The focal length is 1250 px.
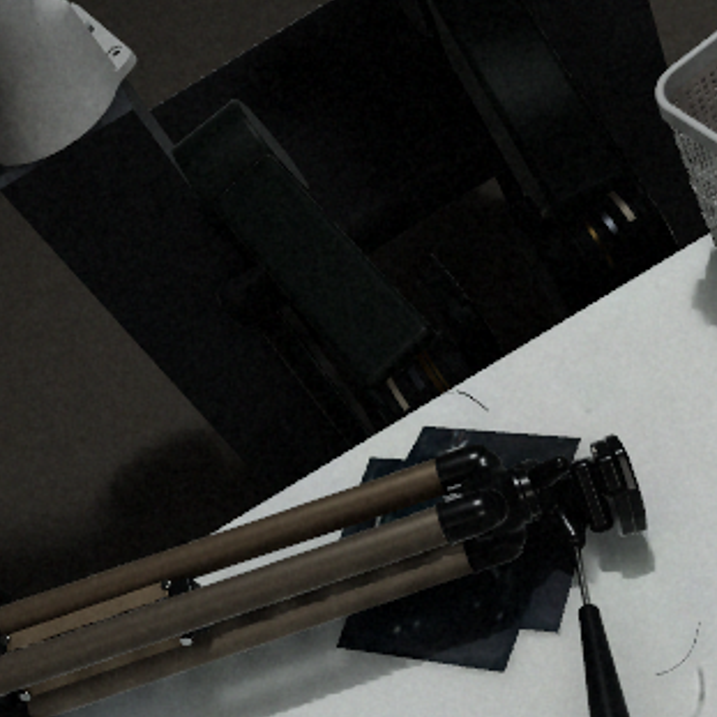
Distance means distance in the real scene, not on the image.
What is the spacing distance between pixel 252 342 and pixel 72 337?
0.765m

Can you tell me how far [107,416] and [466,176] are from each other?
2.754ft

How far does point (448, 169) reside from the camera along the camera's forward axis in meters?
1.308

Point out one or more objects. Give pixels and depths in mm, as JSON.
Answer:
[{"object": "tripod", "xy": [157, 607], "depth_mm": 676}]

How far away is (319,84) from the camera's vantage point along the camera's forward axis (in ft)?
4.852

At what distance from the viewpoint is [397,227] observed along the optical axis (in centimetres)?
132.6

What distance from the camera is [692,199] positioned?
1.504 meters

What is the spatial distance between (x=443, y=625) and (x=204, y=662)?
5.44 inches

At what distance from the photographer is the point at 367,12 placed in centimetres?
152.8

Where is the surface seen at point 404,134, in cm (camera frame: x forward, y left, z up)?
(136.0, -5.2, 23.7)

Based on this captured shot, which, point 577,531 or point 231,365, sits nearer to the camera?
point 577,531

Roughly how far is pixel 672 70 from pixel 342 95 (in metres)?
0.790

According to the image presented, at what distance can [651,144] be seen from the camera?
1426 millimetres

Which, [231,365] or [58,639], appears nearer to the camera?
[58,639]

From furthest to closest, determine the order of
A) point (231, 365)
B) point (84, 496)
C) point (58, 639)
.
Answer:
point (84, 496)
point (231, 365)
point (58, 639)

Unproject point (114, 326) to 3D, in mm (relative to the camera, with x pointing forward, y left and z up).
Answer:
(2065, 380, 48)

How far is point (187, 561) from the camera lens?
71.2cm

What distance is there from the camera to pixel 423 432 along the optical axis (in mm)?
778
